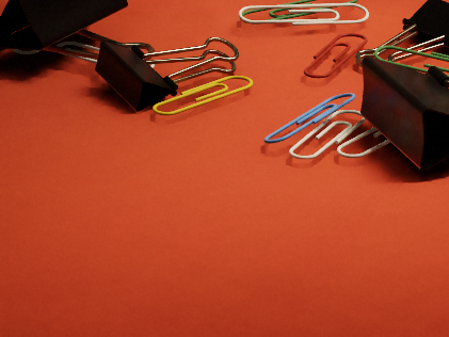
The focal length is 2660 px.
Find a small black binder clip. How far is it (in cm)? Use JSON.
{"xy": [150, 89], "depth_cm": 59.6}
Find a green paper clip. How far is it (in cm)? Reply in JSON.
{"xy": [432, 55], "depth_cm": 60.8}
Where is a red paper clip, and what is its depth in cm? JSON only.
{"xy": [349, 55], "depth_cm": 61.5}
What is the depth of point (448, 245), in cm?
53.0
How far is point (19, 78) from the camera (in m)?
0.610
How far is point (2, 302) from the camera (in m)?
0.509
